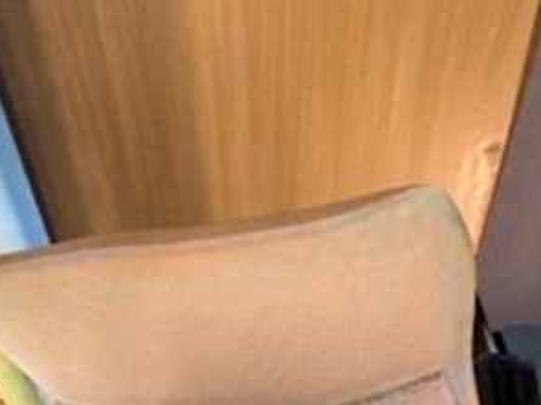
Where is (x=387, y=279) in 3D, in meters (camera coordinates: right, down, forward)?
(0.017, 0.011, 0.087)

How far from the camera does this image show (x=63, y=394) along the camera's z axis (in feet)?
0.346

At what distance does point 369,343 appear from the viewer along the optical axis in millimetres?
93

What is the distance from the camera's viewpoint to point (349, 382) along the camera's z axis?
97 mm

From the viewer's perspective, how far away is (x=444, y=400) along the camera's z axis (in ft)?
0.343

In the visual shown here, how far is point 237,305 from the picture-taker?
90mm

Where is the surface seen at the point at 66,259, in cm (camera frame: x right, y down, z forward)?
(-3.0, 0.8, 9.2)

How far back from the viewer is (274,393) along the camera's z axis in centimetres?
9.9

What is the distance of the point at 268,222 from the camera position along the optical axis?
0.092m

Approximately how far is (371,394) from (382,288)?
23 millimetres

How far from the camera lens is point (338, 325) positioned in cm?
9.1

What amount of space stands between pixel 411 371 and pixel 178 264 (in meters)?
0.041

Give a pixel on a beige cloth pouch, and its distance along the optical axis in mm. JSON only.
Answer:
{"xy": [371, 277], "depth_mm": 87}

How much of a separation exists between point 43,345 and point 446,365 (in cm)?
6.4
